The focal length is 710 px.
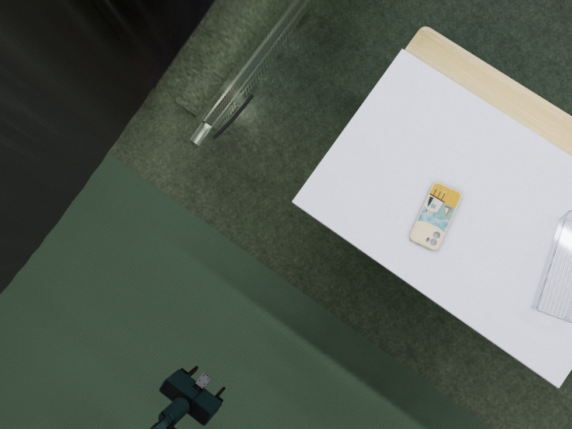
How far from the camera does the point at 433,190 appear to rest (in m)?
1.809

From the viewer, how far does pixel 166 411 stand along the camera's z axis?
5.750ft

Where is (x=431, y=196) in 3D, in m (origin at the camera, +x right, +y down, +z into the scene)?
(0.369, -0.044, 1.807)

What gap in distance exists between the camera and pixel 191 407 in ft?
6.065

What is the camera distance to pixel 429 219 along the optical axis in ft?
5.900

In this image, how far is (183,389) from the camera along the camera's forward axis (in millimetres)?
1855

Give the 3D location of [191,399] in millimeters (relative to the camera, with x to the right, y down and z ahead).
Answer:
(-245, 479, 1844)

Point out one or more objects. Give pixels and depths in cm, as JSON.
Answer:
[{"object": "phone case", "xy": [439, 207], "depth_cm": 180.1}]

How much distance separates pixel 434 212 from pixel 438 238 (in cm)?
6.7

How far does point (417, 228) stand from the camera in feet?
5.894

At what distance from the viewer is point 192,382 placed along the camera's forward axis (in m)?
1.902

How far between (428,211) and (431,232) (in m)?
0.054

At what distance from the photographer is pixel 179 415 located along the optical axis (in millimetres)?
1771

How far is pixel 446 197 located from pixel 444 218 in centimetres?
5.3

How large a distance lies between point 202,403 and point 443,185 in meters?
0.835
